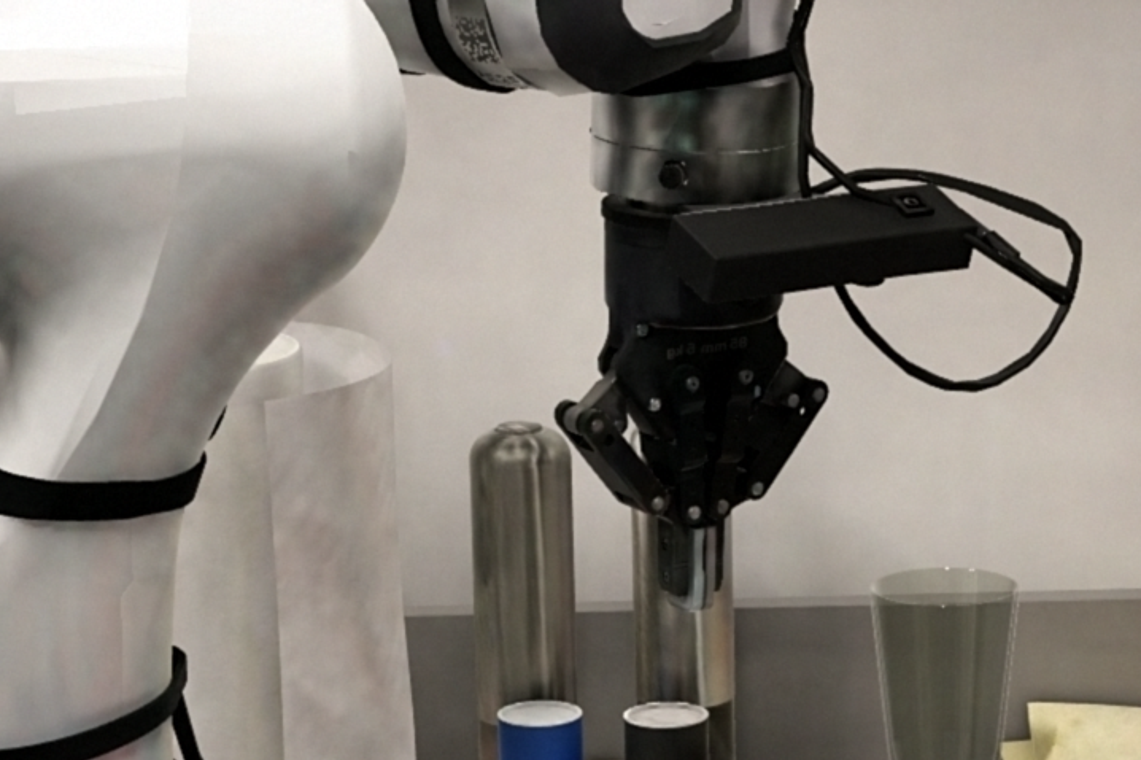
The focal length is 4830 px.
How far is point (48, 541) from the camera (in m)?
1.369
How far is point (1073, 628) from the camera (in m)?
2.504
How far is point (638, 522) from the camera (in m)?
2.378
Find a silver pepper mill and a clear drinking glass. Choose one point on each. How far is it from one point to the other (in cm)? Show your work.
Silver pepper mill: pixel (510, 498), depth ~ 233.3 cm
Clear drinking glass: pixel (952, 717), depth ~ 243.9 cm
Gap in the image plane ~ 24.4 cm
Depth gap = 243.9 - 233.3 = 10.6 cm
Straight-line distance = sqrt(gap in the image plane**2 + depth gap**2) = sqrt(24.4**2 + 10.6**2) = 26.6 cm
